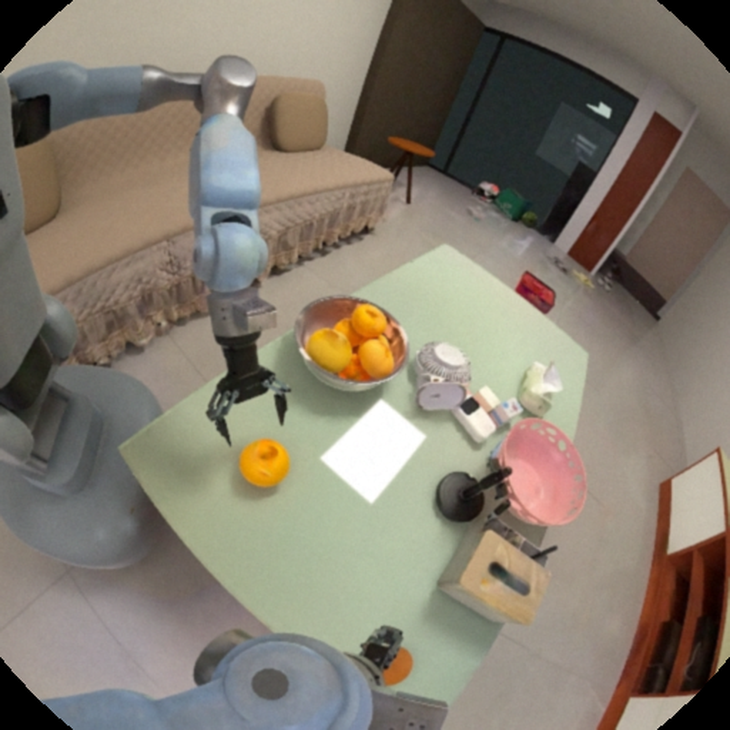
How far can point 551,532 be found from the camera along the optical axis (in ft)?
3.396

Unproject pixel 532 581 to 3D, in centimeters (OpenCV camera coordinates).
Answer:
(30.6, 39.5, 44.0)

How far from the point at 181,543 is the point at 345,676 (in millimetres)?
863

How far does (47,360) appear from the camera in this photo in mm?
340

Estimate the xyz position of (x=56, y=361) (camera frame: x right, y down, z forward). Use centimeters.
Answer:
(-56.6, -0.7, 39.8)

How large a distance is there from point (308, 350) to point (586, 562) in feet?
4.670

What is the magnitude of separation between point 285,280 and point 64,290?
3.344 feet

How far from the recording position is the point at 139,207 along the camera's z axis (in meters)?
0.860

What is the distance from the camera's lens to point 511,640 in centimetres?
73.4

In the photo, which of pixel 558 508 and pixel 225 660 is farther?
pixel 558 508

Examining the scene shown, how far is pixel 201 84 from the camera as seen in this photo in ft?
1.127

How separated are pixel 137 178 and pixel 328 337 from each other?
1.266 m

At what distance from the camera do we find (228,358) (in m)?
0.427

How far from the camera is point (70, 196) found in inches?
32.07

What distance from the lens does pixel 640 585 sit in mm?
917

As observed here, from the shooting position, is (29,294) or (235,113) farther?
(235,113)

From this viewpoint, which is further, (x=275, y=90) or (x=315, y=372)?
(x=275, y=90)
